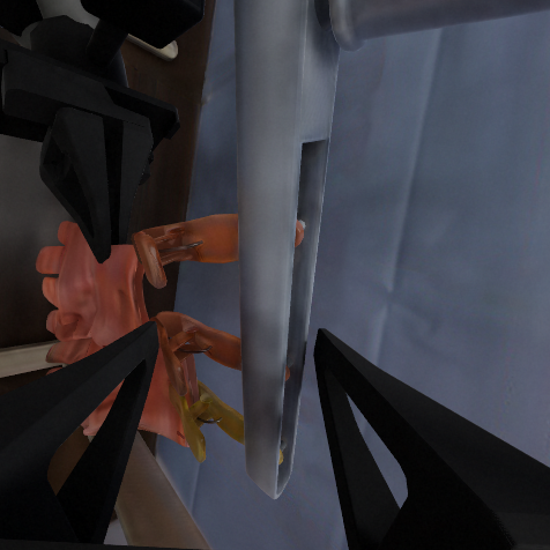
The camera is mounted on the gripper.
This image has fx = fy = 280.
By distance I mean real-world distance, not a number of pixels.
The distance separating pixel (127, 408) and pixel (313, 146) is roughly 0.10 metres.
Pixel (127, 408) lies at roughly 0.09 metres from the camera.
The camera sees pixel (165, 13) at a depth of 0.11 metres.
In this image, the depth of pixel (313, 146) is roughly 0.07 metres.
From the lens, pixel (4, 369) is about 0.27 metres away.
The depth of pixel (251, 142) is 0.07 metres.
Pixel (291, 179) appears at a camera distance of 0.07 metres.
